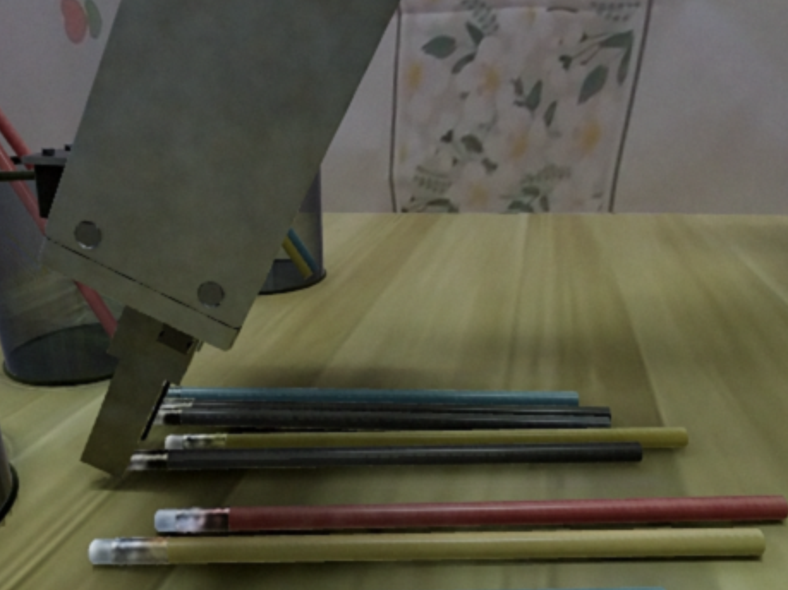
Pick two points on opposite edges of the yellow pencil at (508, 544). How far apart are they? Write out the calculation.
Real span: about 18.5 cm
Edges: (89, 551), (765, 541)
Apparent span = sqrt((765 - 89)^2 + (551 - 541)^2) = 676 px
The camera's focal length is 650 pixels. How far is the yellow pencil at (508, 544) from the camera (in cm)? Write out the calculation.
Distance = focal length * real span / apparent span = 650 * 18.5 / 676 = 17.8 cm
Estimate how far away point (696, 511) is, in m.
0.189
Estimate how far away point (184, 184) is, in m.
0.125
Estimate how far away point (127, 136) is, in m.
0.122
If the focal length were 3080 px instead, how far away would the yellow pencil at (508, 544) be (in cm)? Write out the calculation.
Distance = focal length * real span / apparent span = 3080 * 18.5 / 676 = 84.3 cm
